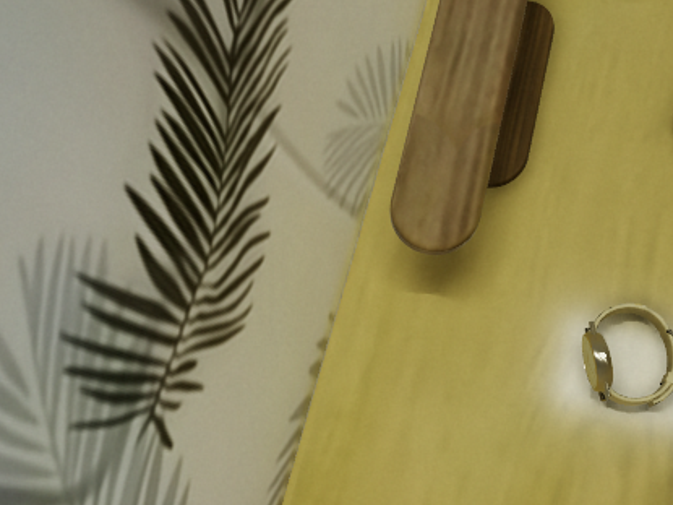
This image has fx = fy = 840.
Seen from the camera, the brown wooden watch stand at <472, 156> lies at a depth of 47.1 cm.
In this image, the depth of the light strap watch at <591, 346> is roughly 45.0 cm.
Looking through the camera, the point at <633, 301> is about 47.9 cm away.
